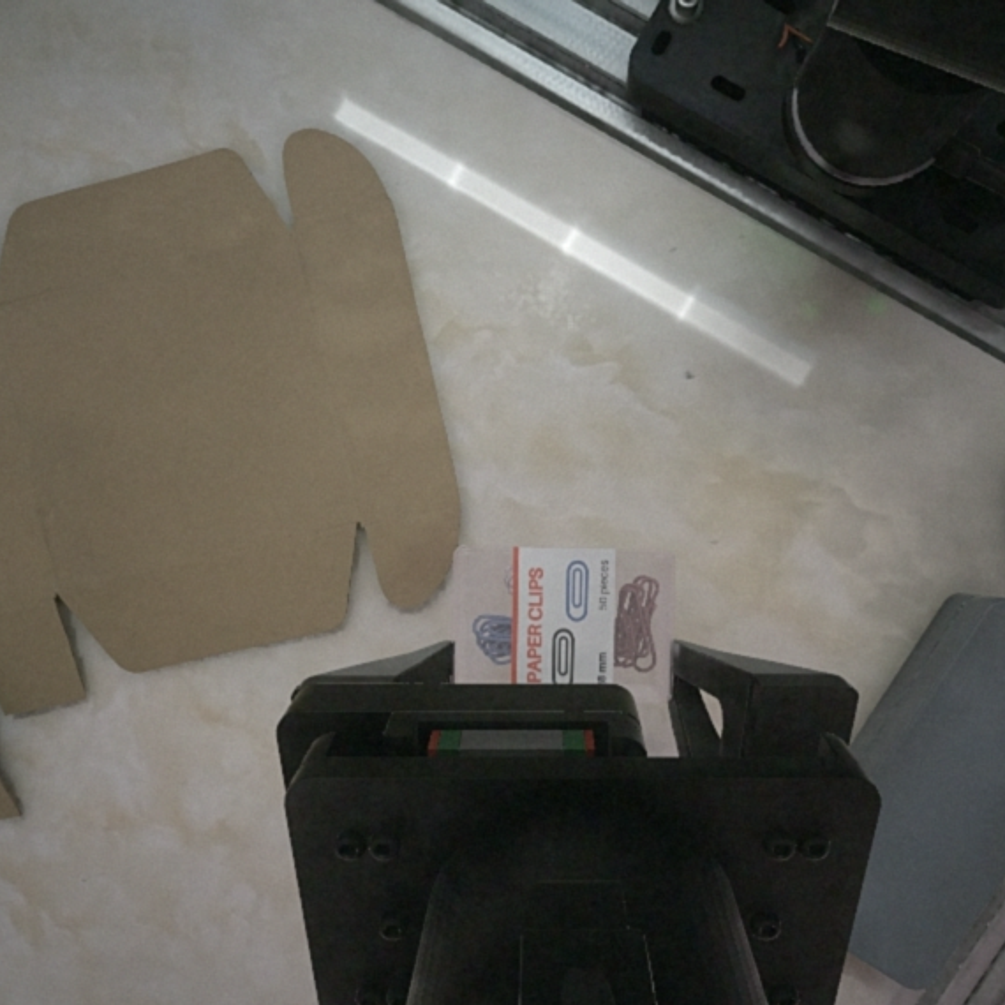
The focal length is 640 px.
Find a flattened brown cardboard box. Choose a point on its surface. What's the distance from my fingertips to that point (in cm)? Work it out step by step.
Where the fingertips would meet: at (561, 659), depth ≈ 21.3 cm
Flattened brown cardboard box: at (175, 515), depth ≈ 30.6 cm
Forward = object depth − fingertip depth = 30.6 − 21.3 = 9.3 cm
Right of the fingertips ≈ -18.1 cm
Down from the fingertips ≈ -5.5 cm
Straight-line distance = √(forward² + right² + down²) = √(9.3² + (-18.1)² + (-5.5)²) = 21.1 cm
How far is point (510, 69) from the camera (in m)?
0.30
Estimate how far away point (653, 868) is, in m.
0.10
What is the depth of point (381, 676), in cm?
13.8
